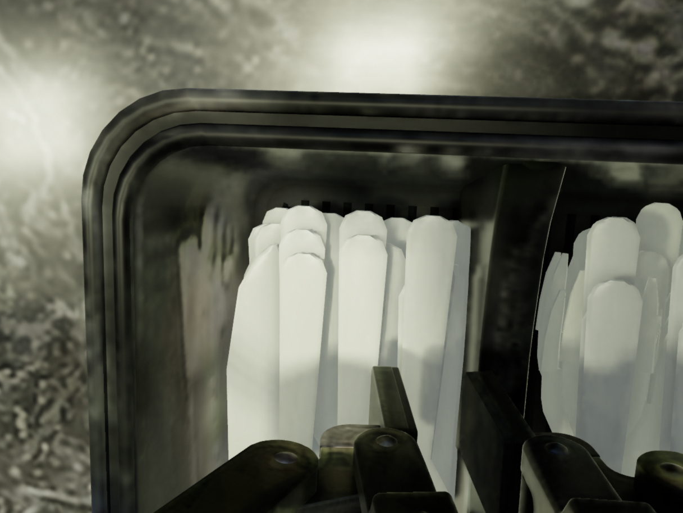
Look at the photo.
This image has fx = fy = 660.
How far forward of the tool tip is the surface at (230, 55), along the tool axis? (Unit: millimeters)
About 69 millimeters.
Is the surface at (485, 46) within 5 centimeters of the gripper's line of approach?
no
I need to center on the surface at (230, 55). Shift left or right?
From what I can see, left.
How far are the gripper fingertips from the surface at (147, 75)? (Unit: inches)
Roughly 5.5 inches.
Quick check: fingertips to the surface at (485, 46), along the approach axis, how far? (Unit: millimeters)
Approximately 57 millimeters.
